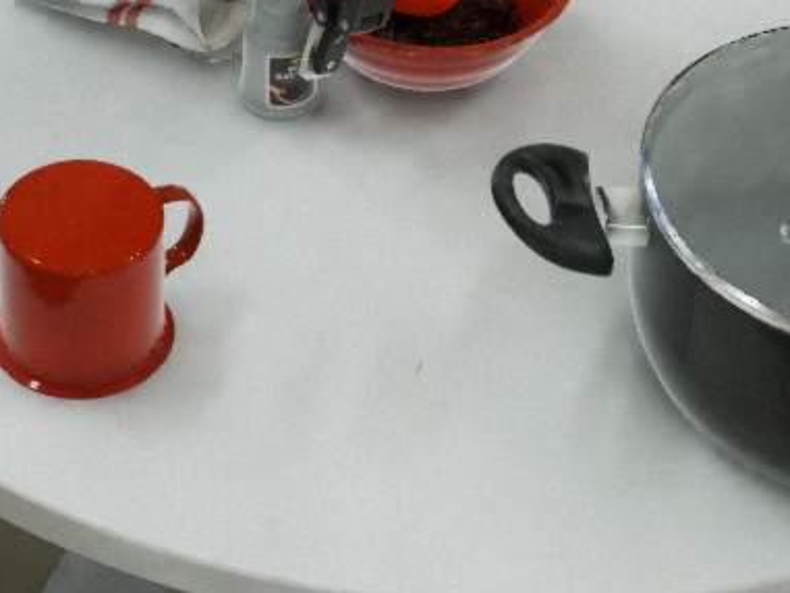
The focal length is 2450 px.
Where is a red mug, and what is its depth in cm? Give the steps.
Location: (98, 324)
Edge pixels: (52, 397), (115, 163)
Size in pixels = sqrt((115 - 52)^2 + (397 - 163)^2) = 242 px
True size ≈ 11.6 cm
Depth = focal length * true size / size in pixels = 2450 * 11.6 / 242 = 117.4 cm
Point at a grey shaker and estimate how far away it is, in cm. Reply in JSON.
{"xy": [262, 94], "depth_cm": 132.4}
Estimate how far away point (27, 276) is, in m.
1.137
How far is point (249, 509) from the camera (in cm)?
113.8
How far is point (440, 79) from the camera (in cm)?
132.8
